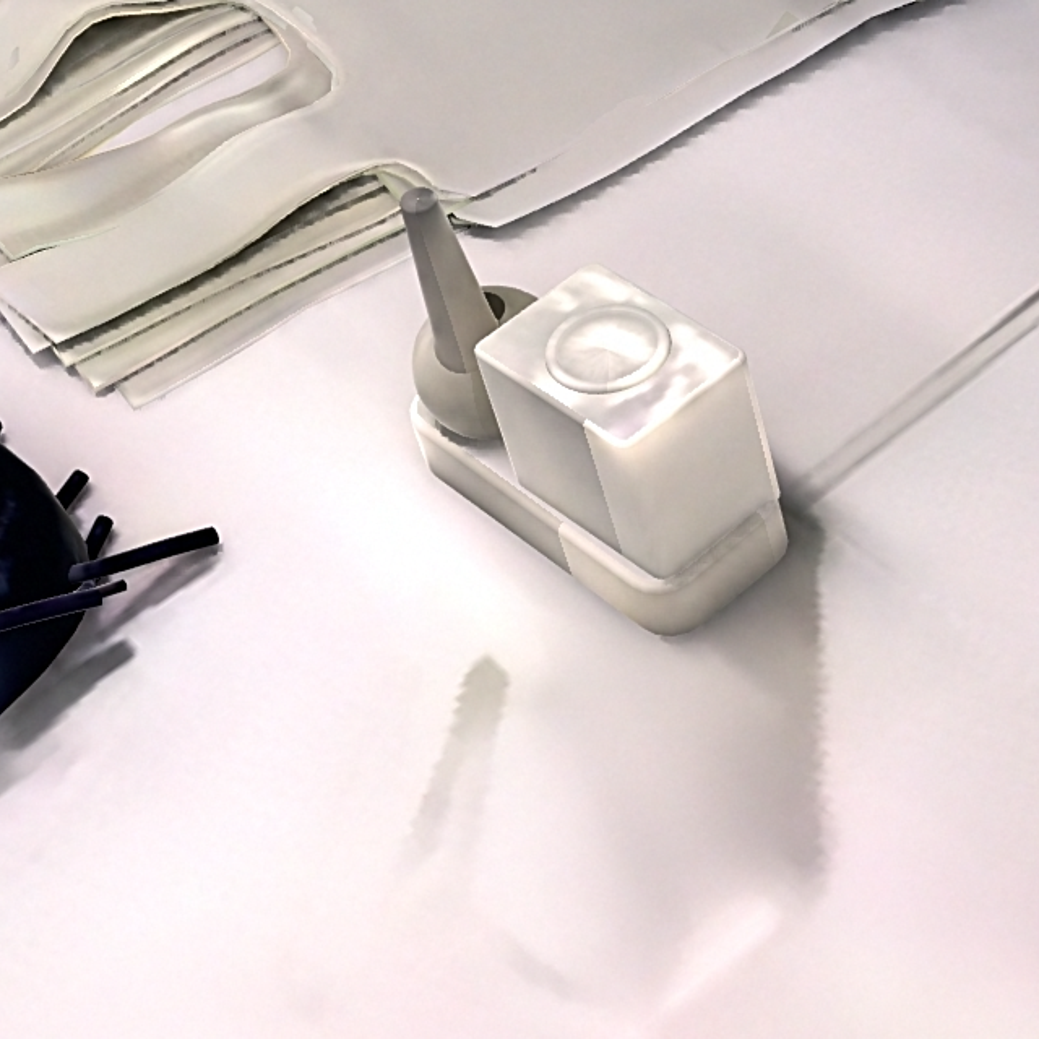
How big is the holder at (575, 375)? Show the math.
Actual size ~ 23.7 cm
Opposite edges: (420, 289), (783, 555)
Size in pixels = sqrt((783 - 420)**2 + (555 - 289)**2) = 450 px
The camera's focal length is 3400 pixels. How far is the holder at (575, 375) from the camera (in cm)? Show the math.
Distance from the camera = focal length * actual size / size in pixels = 3400 * 23.7 / 450 = 179.1 cm
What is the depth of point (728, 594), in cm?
180.2
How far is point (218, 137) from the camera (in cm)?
209.9
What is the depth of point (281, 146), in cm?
206.9
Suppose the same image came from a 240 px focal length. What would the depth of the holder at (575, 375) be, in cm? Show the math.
Distance from the camera = focal length * actual size / size in pixels = 240 * 23.7 / 450 = 12.6 cm
